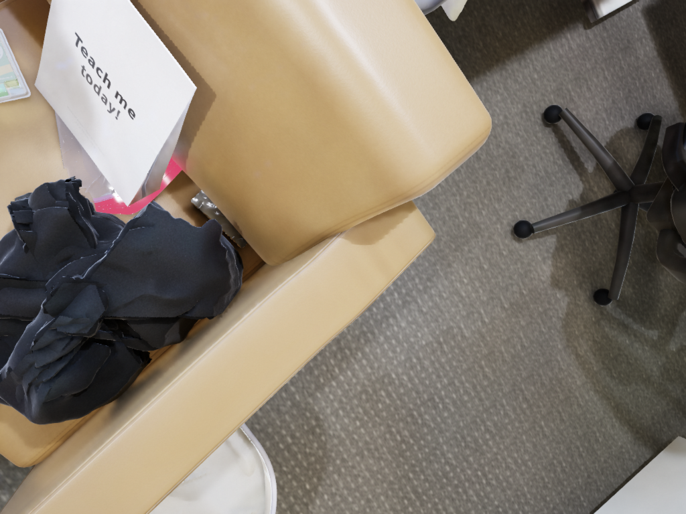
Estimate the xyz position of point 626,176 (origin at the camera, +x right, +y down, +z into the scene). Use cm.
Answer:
(84.2, -23.9, 152.6)

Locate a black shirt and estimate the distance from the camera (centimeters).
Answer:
[143,292], 64.8 centimeters

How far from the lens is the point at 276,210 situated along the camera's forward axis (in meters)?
0.692

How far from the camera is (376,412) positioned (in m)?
1.451

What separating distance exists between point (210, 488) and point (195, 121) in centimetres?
72.3

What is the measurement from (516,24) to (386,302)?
37.28 inches

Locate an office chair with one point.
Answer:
[667,219]

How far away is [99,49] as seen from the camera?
0.638 m

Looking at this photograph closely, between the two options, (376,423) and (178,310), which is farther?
(376,423)

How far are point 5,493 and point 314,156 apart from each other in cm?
114.0

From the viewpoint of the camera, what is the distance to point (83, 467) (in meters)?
0.590

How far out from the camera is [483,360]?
1558 millimetres

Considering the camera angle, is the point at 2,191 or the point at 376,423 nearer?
the point at 2,191

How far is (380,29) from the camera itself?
1.728 feet

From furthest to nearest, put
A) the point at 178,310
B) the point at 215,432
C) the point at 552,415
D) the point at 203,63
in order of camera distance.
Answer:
the point at 552,415 → the point at 178,310 → the point at 215,432 → the point at 203,63

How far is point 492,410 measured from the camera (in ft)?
5.148

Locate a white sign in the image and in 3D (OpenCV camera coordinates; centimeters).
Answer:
[149,88], at (-23.4, -20.3, 62.0)

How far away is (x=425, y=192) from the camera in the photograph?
56.8 cm

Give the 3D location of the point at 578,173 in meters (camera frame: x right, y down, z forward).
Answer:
(0.760, -0.269, 1.661)

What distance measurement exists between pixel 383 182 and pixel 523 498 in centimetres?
143.6
